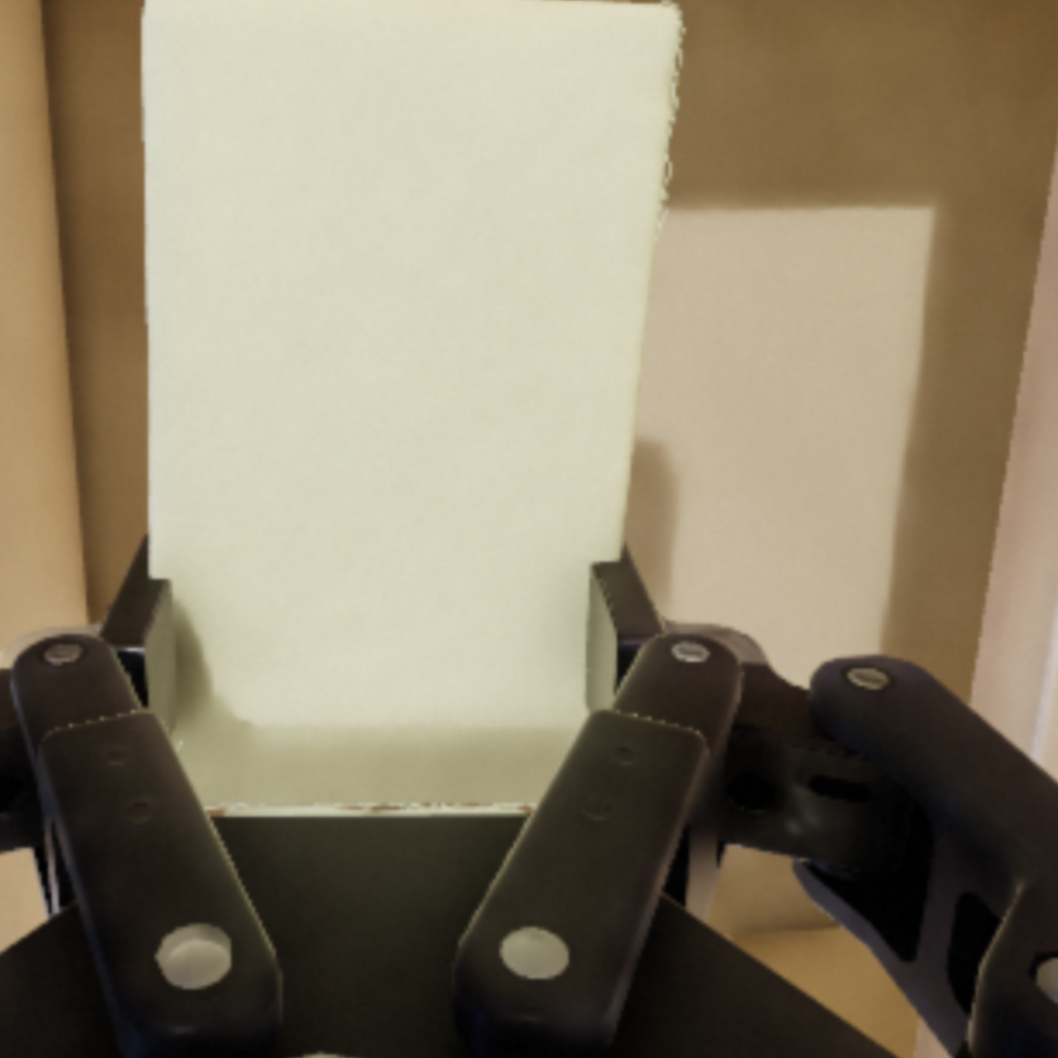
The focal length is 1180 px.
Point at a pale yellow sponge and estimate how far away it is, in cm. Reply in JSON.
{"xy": [325, 304], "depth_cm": 15.2}
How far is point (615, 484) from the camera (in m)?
0.16
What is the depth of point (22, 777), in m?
0.13
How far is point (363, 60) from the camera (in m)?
0.14
